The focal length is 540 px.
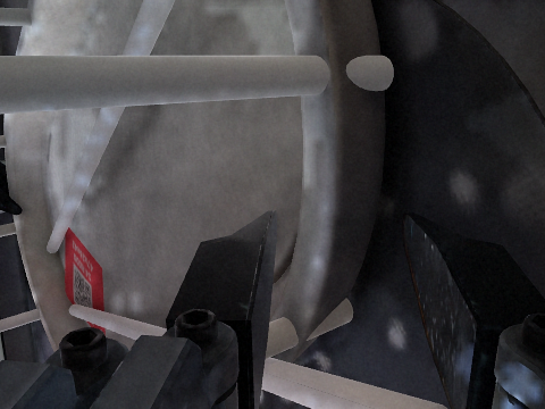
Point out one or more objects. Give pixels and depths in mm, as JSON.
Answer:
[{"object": "white rod", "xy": [38, 88], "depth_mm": 94}]

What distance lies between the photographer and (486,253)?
93 millimetres

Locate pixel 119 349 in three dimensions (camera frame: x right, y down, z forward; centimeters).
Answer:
(-1.9, 1.8, 6.7)

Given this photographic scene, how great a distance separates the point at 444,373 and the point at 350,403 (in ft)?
0.131

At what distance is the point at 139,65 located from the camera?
105 millimetres

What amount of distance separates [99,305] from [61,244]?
87mm

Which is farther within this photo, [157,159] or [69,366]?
[157,159]

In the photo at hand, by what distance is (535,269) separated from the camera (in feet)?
0.432

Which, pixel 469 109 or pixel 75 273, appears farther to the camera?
pixel 75 273

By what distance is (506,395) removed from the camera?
6.6 cm

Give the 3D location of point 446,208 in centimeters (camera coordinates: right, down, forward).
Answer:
(4.9, 0.1, 14.9)

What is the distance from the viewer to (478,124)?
0.448 feet

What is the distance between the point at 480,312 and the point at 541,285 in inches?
2.66

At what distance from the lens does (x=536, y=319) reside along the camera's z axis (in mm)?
66

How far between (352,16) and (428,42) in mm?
22

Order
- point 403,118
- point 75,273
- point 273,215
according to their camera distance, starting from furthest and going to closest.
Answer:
1. point 75,273
2. point 403,118
3. point 273,215

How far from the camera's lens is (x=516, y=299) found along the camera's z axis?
78 millimetres

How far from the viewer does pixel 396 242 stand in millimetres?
167
